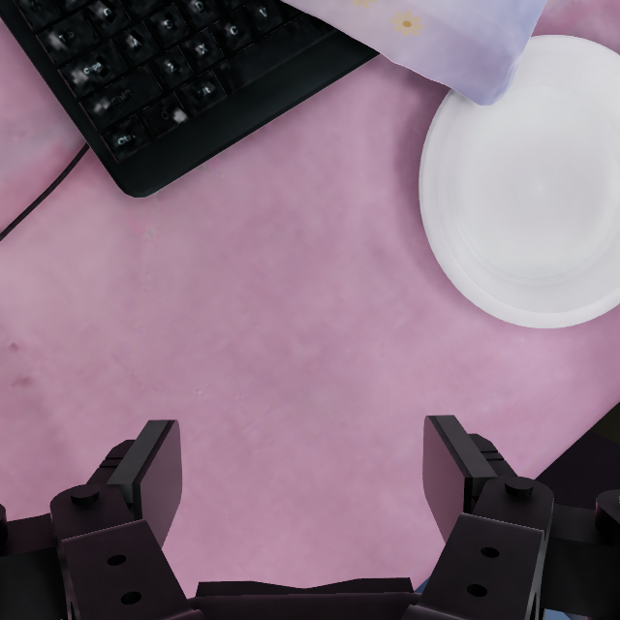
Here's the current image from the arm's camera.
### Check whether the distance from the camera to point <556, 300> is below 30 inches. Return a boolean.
True

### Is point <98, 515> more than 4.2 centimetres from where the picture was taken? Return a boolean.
True

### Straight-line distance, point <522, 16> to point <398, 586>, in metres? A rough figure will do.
Around 0.30 metres, point to point.

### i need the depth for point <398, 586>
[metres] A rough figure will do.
The depth is 0.09 metres.

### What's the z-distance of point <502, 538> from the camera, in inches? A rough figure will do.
3 inches, roughly.

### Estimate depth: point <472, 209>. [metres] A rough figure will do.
Depth: 0.39 metres.

